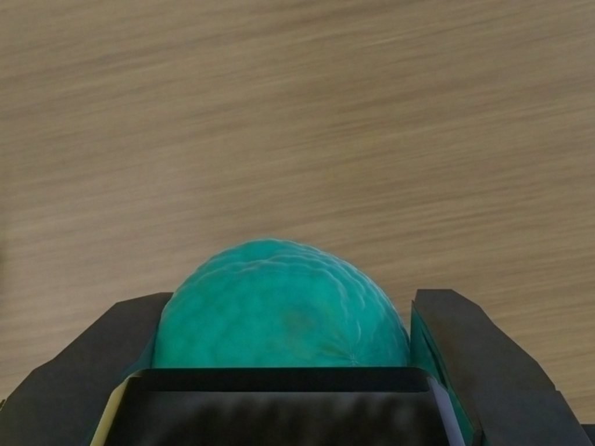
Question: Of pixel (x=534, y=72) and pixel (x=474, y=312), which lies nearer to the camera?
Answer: pixel (x=474, y=312)

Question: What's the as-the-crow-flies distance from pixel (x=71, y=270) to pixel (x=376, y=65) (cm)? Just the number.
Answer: 9.7

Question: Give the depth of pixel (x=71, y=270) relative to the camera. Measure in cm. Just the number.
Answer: 18.5

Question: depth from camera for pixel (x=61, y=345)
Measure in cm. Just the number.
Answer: 19.4

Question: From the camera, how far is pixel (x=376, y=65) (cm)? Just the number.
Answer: 16.3

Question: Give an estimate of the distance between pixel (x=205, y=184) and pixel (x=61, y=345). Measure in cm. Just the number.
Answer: 6.6

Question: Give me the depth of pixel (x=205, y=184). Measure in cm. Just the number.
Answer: 17.5

